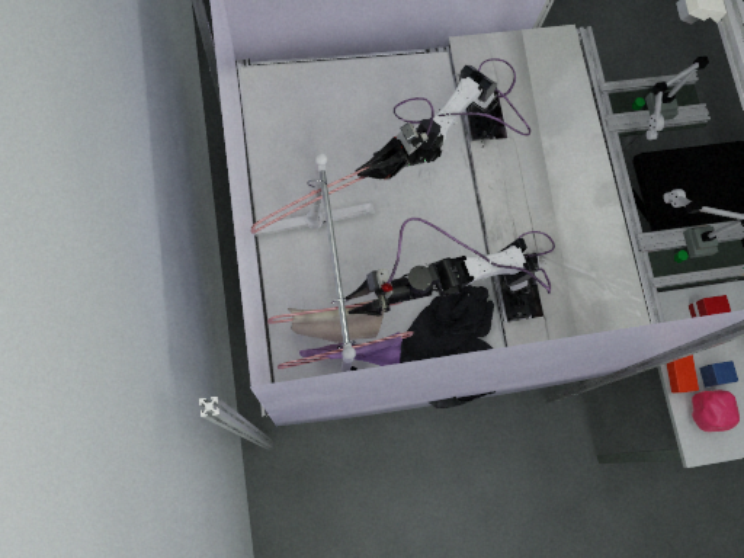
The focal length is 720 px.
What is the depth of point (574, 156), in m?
2.406
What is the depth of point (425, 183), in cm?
234.9
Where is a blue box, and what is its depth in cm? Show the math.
Location: (709, 377)
Edges: (702, 378), (734, 370)
Span in pixels = sqrt((734 - 702)**2 + (378 - 370)**2) = 33 px
Real span ~ 9.6 cm
Distance from the camera = focal length * real span / span in pixels = 720 * 9.6 / 33 = 209.5 cm
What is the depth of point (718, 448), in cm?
220.2
